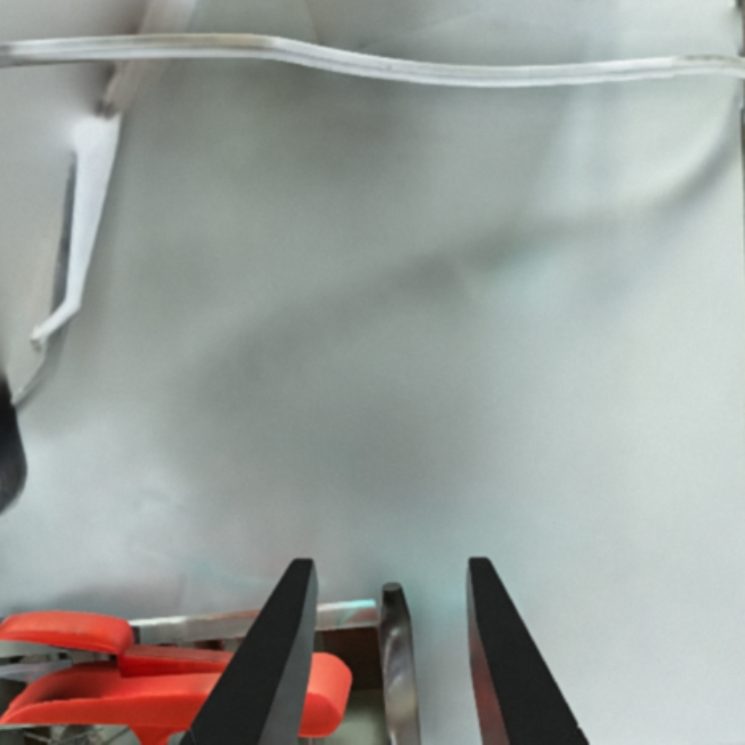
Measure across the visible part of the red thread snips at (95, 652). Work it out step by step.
Actual size ≈ 3.2 cm
Opposite edges: (85, 723), (101, 614)
Apparent size = √((101 − 85)² + (723 − 614)²) = 110 px
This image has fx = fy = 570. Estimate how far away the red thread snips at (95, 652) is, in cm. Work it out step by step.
Distance = focal length × actual size / apparent size = 570 × 3.2 / 110 = 16.6 cm
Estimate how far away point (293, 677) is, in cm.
9.7
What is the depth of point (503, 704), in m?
0.085
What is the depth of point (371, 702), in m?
0.210
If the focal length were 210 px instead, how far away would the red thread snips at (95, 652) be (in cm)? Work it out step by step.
Distance = focal length × actual size / apparent size = 210 × 3.2 / 110 = 6.1 cm
